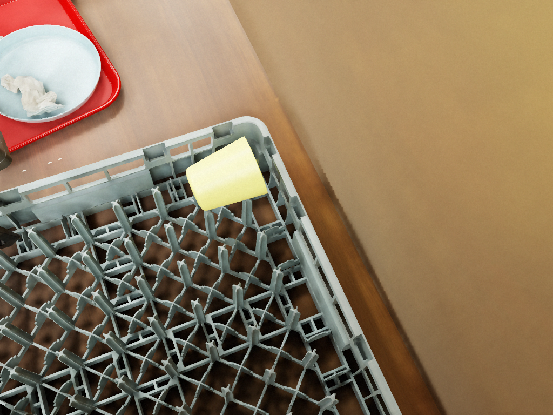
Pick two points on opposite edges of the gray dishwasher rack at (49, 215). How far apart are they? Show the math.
Real size ≈ 33.3 cm
Opposite edges: (201, 129), (201, 391)
Size in pixels = 391 − 129 = 262 px
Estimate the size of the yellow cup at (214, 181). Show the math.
Real size ≈ 8.4 cm
Opposite edges: (192, 191), (257, 163)
Size in pixels = √((257 − 192)² + (191 − 163)²) = 71 px
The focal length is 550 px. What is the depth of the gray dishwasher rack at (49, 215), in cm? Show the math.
Depth = focal length × real size / size in pixels = 550 × 33.3 / 262 = 69.9 cm
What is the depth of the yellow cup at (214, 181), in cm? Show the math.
Depth = focal length × real size / size in pixels = 550 × 8.4 / 71 = 65.1 cm
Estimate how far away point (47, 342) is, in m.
0.701
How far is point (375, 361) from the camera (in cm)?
61.4
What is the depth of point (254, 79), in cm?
89.7
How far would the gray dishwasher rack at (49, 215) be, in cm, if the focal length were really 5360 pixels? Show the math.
Depth = focal length × real size / size in pixels = 5360 × 33.3 / 262 = 681.3 cm
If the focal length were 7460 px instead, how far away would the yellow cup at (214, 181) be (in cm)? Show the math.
Depth = focal length × real size / size in pixels = 7460 × 8.4 / 71 = 882.6 cm
